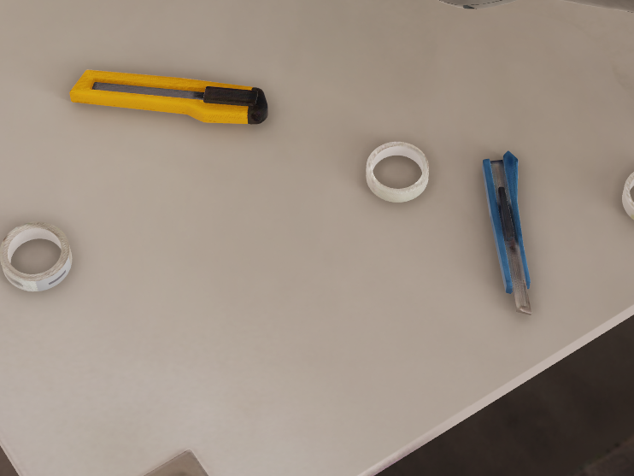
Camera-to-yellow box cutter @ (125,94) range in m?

1.37

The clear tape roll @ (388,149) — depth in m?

1.34

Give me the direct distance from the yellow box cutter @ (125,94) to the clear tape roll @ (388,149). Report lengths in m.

0.20

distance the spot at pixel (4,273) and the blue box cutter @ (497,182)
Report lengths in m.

0.36

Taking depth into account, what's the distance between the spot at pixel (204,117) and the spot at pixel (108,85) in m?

0.08

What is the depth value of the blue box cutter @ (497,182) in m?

1.33

